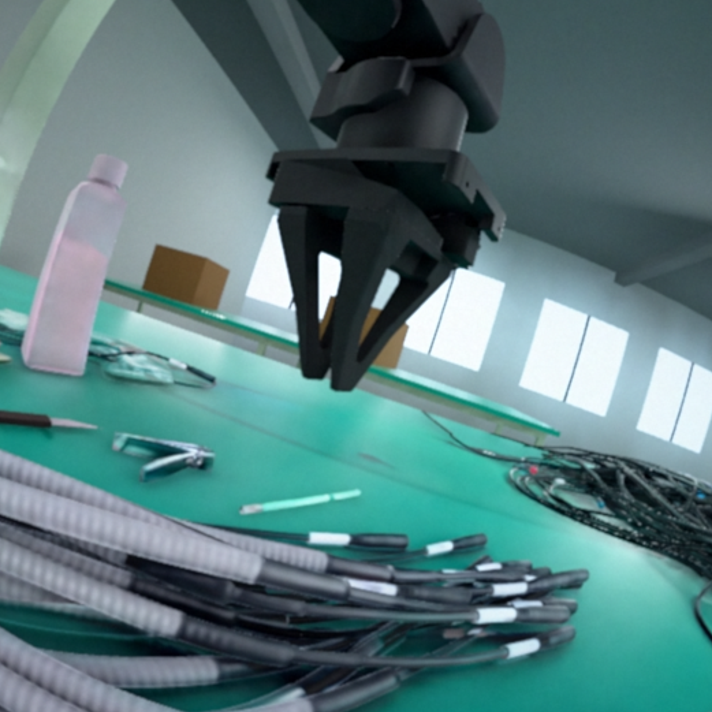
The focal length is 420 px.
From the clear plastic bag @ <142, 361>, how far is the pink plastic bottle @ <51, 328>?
About 155 millimetres
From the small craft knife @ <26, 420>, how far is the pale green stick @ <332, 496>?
About 178 millimetres
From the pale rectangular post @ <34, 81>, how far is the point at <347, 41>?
About 215 millimetres
